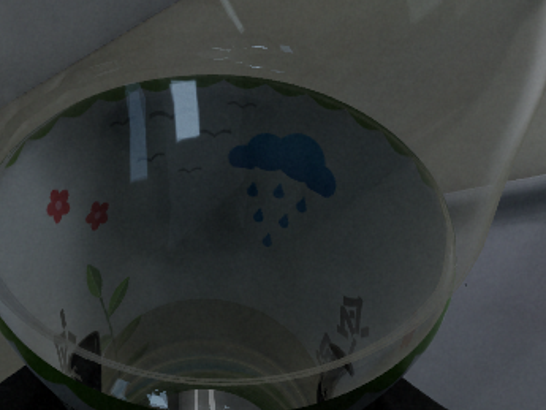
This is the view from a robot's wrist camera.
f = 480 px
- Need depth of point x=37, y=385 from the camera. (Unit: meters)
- 0.080 m
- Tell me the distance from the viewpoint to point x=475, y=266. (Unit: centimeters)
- 24.1 cm
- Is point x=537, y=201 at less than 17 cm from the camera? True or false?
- false
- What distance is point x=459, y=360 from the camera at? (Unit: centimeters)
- 21.1 cm
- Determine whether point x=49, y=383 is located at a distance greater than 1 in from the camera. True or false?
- true
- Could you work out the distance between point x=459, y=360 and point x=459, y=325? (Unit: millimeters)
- 17 mm
